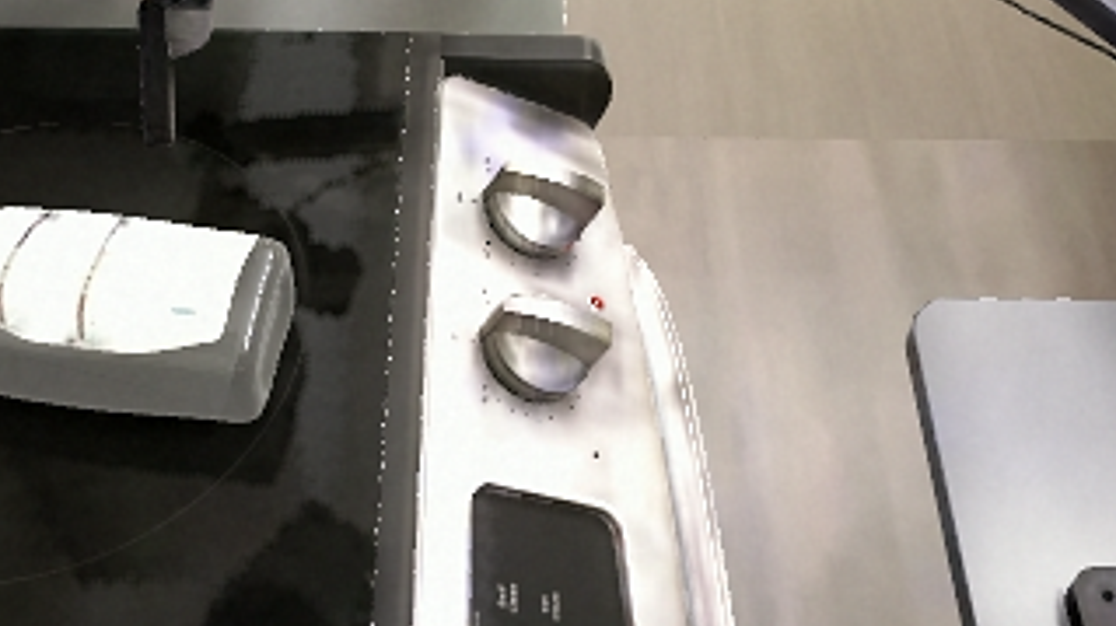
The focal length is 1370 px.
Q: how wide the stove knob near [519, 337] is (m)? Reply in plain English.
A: Just about 0.053 m.
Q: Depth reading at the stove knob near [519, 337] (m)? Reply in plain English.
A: Close to 0.600 m.
